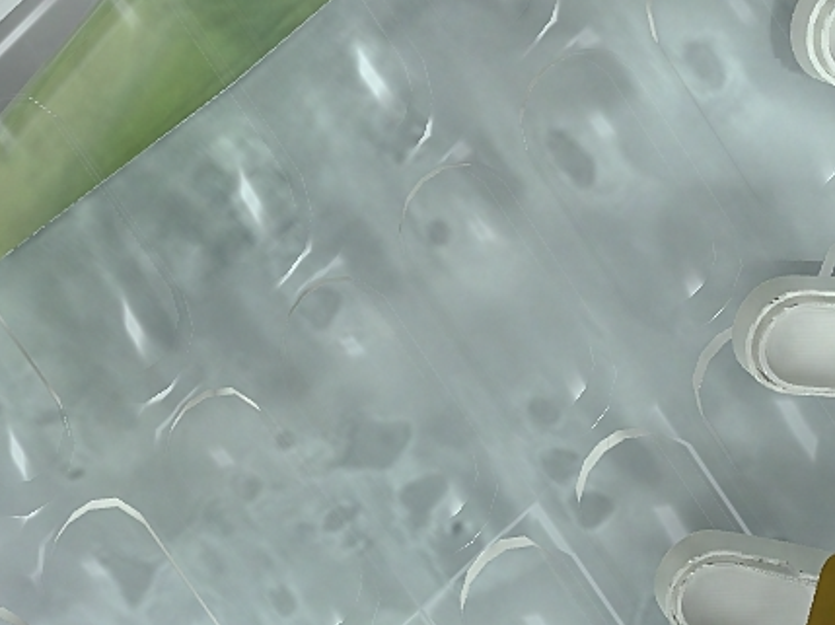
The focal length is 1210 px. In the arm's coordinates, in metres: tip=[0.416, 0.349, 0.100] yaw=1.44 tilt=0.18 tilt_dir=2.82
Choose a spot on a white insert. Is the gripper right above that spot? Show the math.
White insert: at (726, 592)
Going straight down, the gripper lands at: (181, 109)
Offset right in the image ≈ 0.119 m
Offset up in the image ≈ -0.103 m
Image right, in the arm's axes = (cos(yaw), sin(yaw)) = (cos(1.44), sin(1.44)) = (0.130, 0.991)
Image up, in the arm's axes = (-sin(yaw), cos(yaw)) = (-0.991, 0.130)
Move = offset right · image right + offset up · image up = 0.119 · (0.130, 0.991) + (-0.103) · (-0.991, 0.130) = (0.118, 0.105) m
Goal = tip + move = (0.416, 0.349) + (0.118, 0.105) = (0.534, 0.454) m
Distance to move = √(0.118² + 0.105²) = 0.158 m
Lined up (within 0.02 m)? 0.158 ≥ 0.02, so no
